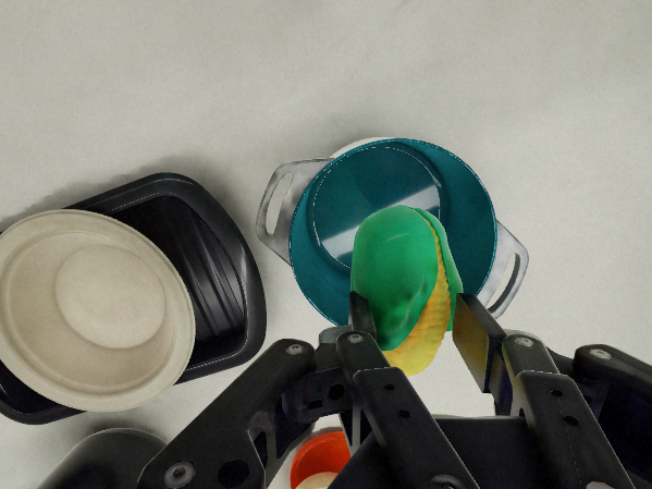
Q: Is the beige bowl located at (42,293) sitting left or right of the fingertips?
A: left
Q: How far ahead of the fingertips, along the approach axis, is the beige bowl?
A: about 4.9 inches
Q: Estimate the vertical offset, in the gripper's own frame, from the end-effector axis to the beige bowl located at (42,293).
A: down by 2.0 inches
